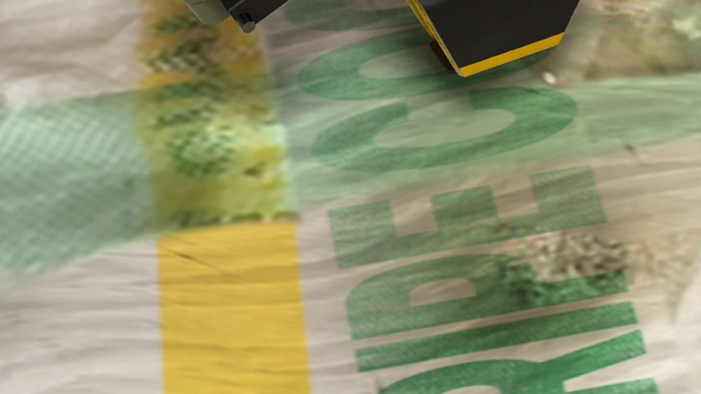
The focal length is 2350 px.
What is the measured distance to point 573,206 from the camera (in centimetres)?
72.7

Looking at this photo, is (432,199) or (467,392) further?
(432,199)

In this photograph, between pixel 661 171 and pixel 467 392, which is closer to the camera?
pixel 467 392

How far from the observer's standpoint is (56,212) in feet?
2.42

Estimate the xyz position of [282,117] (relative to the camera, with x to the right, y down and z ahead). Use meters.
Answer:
(-0.022, -0.026, 0.758)

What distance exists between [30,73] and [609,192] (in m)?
0.20

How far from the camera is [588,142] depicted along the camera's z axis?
2.438 ft

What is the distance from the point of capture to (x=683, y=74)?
0.76 metres

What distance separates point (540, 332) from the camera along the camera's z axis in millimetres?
697

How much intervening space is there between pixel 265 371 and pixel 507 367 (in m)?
0.07

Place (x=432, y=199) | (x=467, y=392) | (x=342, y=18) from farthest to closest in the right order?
(x=342, y=18) > (x=432, y=199) > (x=467, y=392)

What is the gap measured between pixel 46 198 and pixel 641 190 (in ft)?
0.61

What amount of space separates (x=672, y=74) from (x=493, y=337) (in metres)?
0.12

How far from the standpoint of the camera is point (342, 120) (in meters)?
0.76

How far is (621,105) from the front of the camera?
2.468 ft

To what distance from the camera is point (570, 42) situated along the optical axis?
0.77 meters

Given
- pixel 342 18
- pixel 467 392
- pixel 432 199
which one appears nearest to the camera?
pixel 467 392

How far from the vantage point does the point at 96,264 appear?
0.72m

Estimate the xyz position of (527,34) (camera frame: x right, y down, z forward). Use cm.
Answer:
(5.4, -5.0, 72.0)

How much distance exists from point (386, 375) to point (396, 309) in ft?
0.08

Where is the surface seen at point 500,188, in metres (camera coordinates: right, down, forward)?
(0.047, -0.003, 0.733)

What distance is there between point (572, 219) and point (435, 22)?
7.7 centimetres
